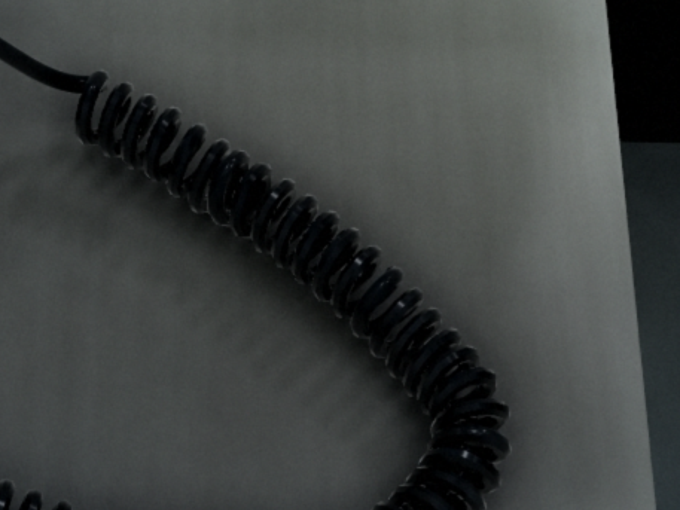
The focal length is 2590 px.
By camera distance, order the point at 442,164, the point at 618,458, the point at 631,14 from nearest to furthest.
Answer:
the point at 618,458 → the point at 442,164 → the point at 631,14

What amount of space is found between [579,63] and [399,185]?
49 millimetres

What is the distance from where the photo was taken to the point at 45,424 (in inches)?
18.46

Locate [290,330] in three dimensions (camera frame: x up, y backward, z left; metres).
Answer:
(-0.014, -0.484, 0.009)

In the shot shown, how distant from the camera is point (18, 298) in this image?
484 mm

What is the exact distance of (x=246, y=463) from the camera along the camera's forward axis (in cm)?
46.7

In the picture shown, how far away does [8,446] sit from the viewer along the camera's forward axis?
46.6 cm

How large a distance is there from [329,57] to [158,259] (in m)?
0.060

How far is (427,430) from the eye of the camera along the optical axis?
0.473 meters

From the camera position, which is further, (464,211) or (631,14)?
(631,14)

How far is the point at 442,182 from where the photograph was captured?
505 millimetres

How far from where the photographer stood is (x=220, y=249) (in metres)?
0.493

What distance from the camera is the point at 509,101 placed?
1.697 feet

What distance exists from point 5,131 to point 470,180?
0.300ft

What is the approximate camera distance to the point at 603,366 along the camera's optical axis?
1.587 ft

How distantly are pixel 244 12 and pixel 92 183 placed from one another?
5.2cm

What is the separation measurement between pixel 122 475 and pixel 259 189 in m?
0.064

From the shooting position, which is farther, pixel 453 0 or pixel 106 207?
pixel 453 0

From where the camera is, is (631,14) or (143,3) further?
(631,14)

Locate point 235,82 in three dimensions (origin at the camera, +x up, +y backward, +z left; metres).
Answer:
(0.034, -0.516, 0.021)

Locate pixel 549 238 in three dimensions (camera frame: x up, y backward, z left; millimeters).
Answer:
(3, -499, -40)

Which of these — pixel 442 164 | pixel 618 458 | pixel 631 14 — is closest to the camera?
pixel 618 458
